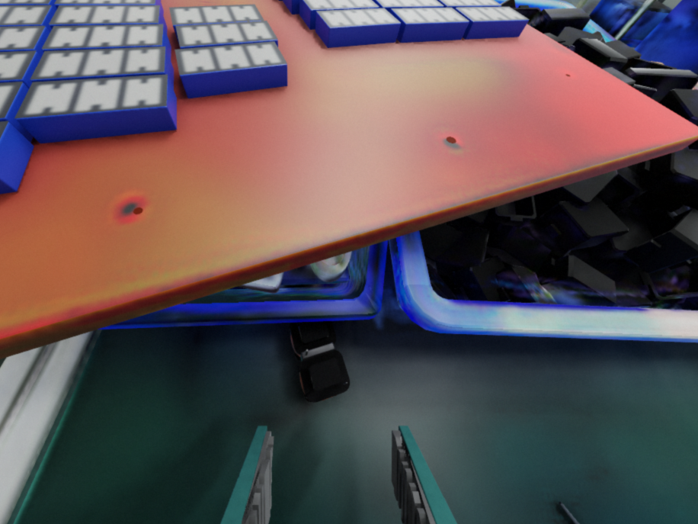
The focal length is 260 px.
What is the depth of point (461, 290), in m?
0.205
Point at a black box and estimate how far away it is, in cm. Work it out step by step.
Position in the image: (585, 233)
Opposite edges: (576, 204), (593, 246)
Size in pixels = √((593 - 576)² + (246 - 204)²) = 45 px
True size ≈ 3.6 cm
Distance = focal length · true size / size in pixels = 260 · 3.6 / 45 = 20.8 cm
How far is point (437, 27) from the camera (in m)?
0.151
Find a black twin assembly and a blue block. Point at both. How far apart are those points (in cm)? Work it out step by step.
Black twin assembly: pixel (314, 339), depth ≈ 17.3 cm
Blue block: pixel (254, 59), depth ≈ 11.0 cm
Gap across the image ≈ 14.4 cm
Depth gap = 17.3 - 11.0 = 6.3 cm
Straight-line distance = √(gap across the image² + depth gap²) = √(14.4² + 6.3²) = 15.7 cm
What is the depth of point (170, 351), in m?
0.196
